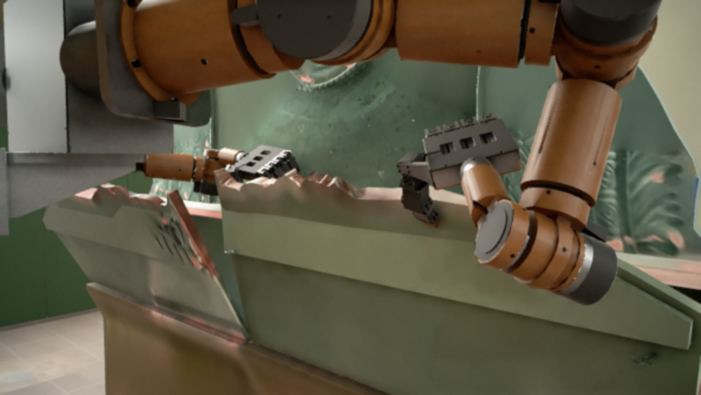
Estimate, in the real 3D scene, the distance from the surface at [316, 120] to the surface at [230, 10]. Report lengths in inches. Format: JSON -> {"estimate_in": 34.8}
I need to know: is the surface at [230, 10] over 54 in from the camera? Format: JSON -> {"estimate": false}
Where along the depth axis is the surface at [510, 139], counting from the camera? Report lengths in inches. Format: JSON -> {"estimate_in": 30.3}
